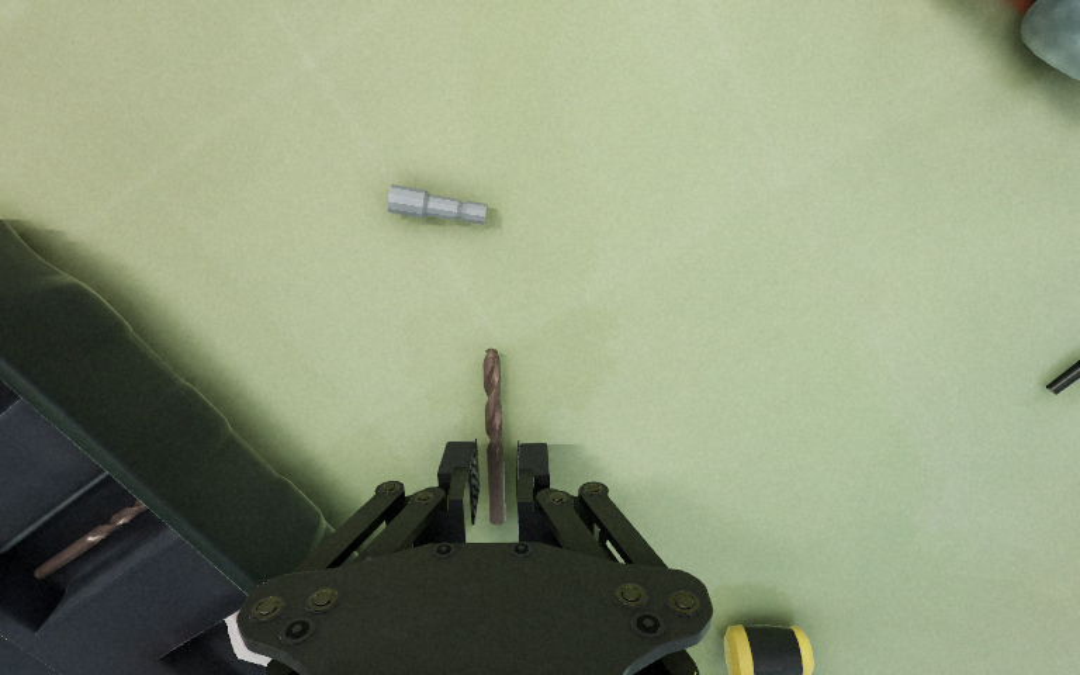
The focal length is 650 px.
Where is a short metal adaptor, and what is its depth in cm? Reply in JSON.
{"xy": [476, 211], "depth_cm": 16.8}
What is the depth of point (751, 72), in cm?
16.1
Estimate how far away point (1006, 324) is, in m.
0.187
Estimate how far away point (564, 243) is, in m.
0.178
